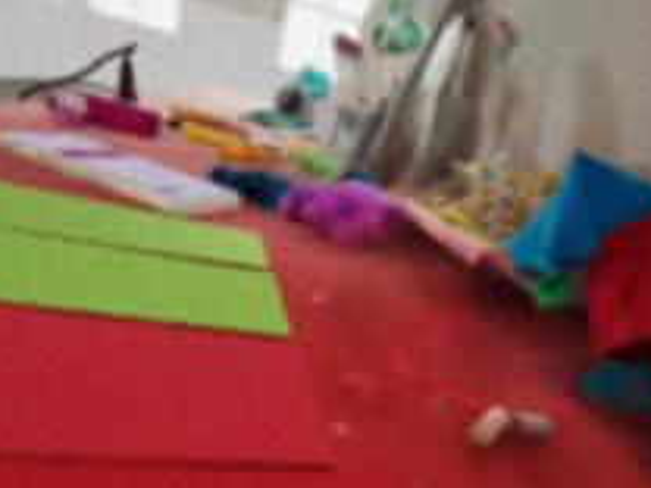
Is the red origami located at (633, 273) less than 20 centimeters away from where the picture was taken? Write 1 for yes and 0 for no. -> 0
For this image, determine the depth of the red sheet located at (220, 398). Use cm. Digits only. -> 14.3
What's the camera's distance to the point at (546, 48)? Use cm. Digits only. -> 70.1
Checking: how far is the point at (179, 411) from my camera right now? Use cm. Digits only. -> 13.2
